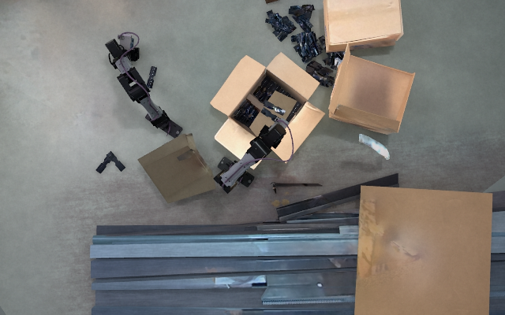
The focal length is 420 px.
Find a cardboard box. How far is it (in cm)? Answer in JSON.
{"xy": [383, 97], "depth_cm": 209.4}
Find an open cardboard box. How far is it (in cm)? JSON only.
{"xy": [230, 130], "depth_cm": 213.9}
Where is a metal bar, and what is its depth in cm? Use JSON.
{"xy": [108, 267], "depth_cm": 212.2}
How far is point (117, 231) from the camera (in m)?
2.21
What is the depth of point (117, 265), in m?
2.12
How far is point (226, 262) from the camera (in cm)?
215.5
